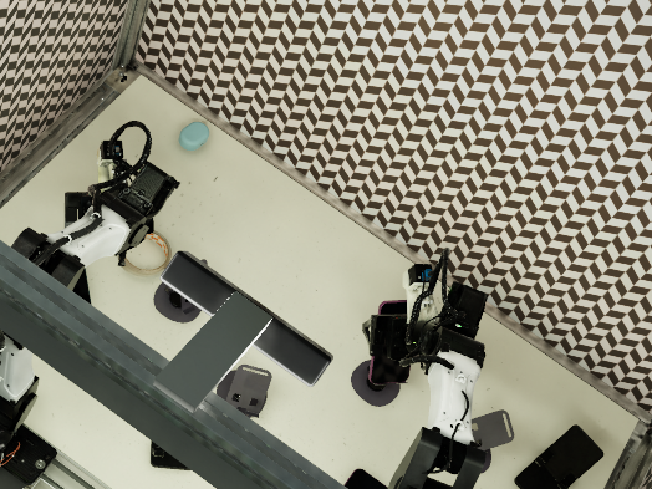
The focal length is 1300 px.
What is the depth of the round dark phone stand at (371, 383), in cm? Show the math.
Actual span: about 8.3 cm
Opposite edges: (353, 372), (395, 397)
Apparent span = sqrt((395 - 353)^2 + (397 - 372)^2) = 49 px
Distance = focal length * actual span / apparent span = 1300 * 8.3 / 49 = 220.2 cm
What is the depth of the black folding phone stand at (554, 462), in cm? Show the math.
Actual span: about 7.1 cm
Opposite edges: (543, 450), (573, 482)
Apparent span = sqrt((573 - 543)^2 + (482 - 450)^2) = 44 px
Distance = focal length * actual span / apparent span = 1300 * 7.1 / 44 = 209.8 cm
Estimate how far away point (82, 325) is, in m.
1.032
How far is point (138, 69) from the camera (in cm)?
245.6
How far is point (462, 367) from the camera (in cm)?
179.7
